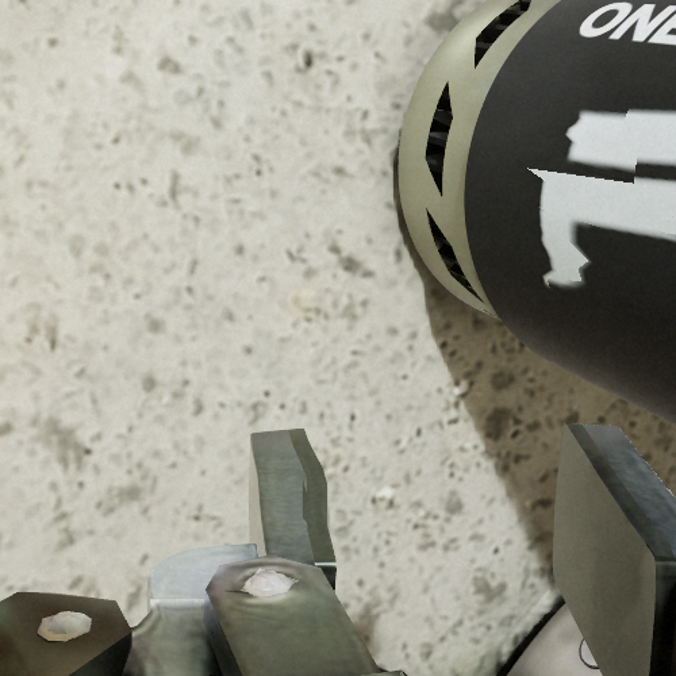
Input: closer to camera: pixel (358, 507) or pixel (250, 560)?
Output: Pretty sure it's pixel (250, 560).
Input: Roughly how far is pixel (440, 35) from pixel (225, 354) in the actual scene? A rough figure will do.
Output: approx 0.10 m
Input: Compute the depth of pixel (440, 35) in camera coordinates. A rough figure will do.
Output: Estimated at 0.35 m.
